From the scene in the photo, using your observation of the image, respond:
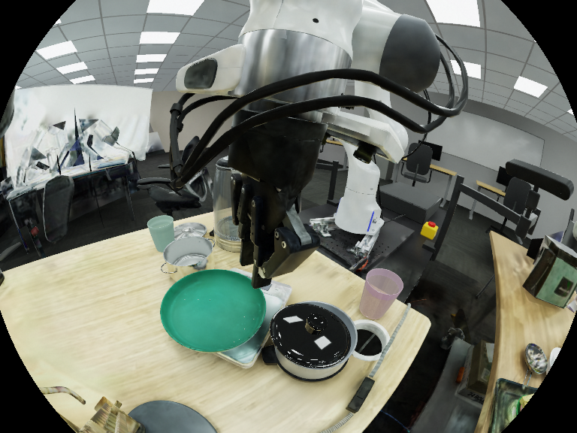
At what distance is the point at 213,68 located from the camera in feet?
0.369

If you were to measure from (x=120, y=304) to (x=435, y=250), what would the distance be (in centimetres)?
104.9

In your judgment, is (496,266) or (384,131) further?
(496,266)

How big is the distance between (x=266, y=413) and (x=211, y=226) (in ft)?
1.826

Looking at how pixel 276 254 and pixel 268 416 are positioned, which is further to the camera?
pixel 268 416

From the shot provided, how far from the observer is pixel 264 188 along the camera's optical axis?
16.3cm

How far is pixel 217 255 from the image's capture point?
20.22 inches

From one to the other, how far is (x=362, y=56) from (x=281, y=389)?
0.415 m

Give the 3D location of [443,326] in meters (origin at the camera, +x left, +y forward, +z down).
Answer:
(-1.095, 1.043, 0.777)

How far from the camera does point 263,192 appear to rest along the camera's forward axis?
166 mm

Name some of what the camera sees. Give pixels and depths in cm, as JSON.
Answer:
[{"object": "small silver metal pot", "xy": [188, 249], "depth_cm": 48.6}, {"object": "gray braided lamp cable", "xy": [364, 387], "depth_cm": 21.5}, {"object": "pink cup", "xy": [371, 307], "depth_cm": 34.1}, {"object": "green plate", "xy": [214, 307], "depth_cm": 33.0}]

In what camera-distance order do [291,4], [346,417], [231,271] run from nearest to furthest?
1. [291,4]
2. [346,417]
3. [231,271]

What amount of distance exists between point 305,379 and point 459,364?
1.232 meters

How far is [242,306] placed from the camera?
34.1 centimetres

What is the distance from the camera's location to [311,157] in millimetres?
147

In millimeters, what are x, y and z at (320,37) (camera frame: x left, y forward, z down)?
(-19, 90, -105)

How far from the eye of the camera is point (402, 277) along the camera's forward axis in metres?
0.581

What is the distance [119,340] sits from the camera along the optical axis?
23.6 centimetres
